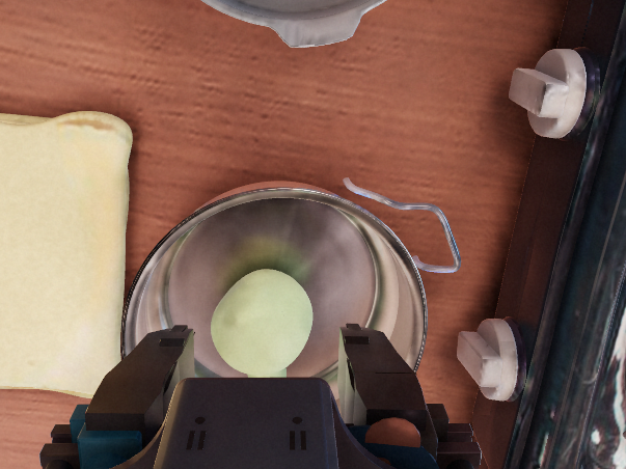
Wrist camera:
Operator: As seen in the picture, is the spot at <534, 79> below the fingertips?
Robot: No.
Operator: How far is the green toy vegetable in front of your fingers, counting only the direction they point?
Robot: 0.7 centimeters.
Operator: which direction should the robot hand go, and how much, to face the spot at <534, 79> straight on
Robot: 7.8 centimeters to the right, 7.9 centimeters up.
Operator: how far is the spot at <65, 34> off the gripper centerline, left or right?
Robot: 6.5 centimeters to the left.
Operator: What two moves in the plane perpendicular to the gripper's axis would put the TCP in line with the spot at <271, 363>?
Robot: 0.1 centimeters to the right, 0.8 centimeters down.
